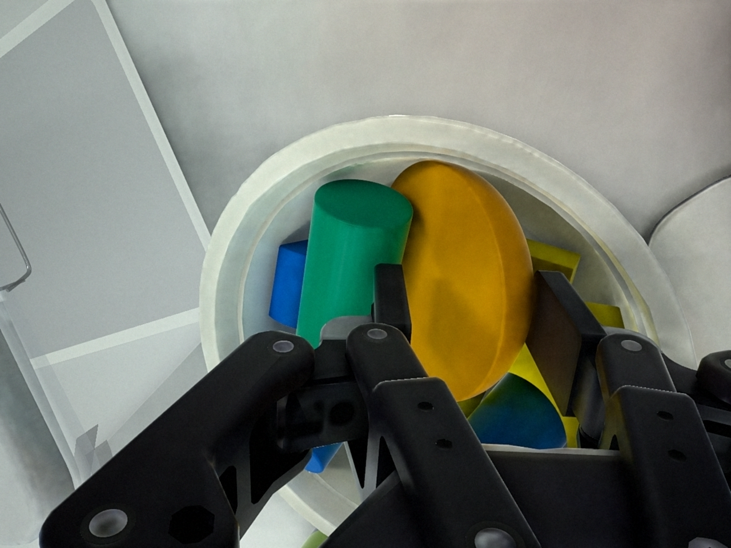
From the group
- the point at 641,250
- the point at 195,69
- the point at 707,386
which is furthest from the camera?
the point at 195,69

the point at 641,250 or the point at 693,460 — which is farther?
the point at 641,250

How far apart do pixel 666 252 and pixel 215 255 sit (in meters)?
0.143

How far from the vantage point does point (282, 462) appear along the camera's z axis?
12.3 centimetres

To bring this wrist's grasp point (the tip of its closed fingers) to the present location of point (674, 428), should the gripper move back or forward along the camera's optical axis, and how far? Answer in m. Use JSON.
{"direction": "back", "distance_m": 0.078}

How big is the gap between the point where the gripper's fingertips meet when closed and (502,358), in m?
0.021

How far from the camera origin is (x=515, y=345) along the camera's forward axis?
0.534 feet

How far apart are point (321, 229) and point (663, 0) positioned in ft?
0.385

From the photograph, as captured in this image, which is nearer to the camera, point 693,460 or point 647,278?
point 693,460

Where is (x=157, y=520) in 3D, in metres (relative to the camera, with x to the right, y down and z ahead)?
(-0.026, 0.031, 0.079)

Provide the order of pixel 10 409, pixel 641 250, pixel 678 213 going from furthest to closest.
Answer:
pixel 678 213 → pixel 10 409 → pixel 641 250

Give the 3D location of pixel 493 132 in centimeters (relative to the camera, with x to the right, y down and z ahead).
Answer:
(3.1, -3.4, 15.2)

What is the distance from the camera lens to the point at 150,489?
0.084m

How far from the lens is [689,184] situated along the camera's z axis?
191 millimetres

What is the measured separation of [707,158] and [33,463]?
0.211 metres

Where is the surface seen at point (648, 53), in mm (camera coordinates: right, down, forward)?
(83, -65, 184)

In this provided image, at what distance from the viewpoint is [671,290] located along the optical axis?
0.146 metres

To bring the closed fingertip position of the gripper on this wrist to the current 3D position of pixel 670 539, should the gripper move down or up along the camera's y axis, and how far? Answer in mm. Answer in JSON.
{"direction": "down", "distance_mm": 26}

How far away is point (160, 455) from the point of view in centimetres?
9.0

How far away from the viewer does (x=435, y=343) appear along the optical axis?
18.7cm

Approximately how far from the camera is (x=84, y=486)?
83 millimetres

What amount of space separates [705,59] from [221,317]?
6.62 inches

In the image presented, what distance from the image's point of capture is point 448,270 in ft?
0.578

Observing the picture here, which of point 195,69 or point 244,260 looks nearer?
point 244,260

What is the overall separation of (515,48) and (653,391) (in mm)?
132

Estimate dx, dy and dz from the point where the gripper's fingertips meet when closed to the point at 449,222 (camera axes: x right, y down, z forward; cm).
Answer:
(-0.4, -2.0, 0.1)

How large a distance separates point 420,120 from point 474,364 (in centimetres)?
6.6
